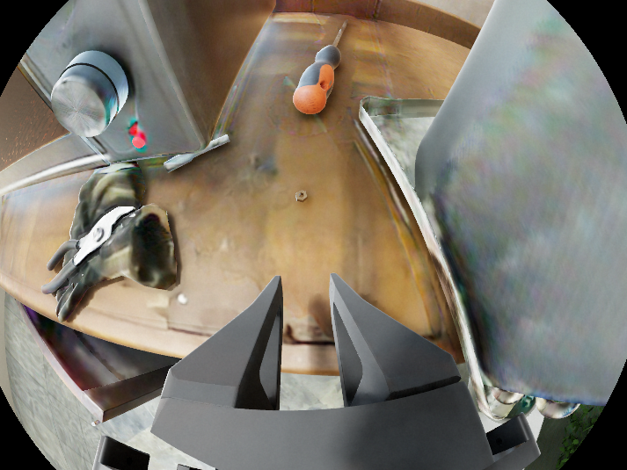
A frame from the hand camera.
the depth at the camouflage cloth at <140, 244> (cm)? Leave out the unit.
12.4
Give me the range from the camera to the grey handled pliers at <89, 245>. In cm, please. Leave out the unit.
12.7
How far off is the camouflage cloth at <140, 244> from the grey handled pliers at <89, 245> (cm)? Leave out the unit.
6.8
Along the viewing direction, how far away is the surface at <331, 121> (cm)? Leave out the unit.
18.9
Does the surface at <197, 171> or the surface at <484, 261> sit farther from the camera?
surface at <197, 171>
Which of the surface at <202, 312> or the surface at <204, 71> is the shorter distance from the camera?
surface at <204, 71>
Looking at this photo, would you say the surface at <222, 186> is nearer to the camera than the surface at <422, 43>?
yes
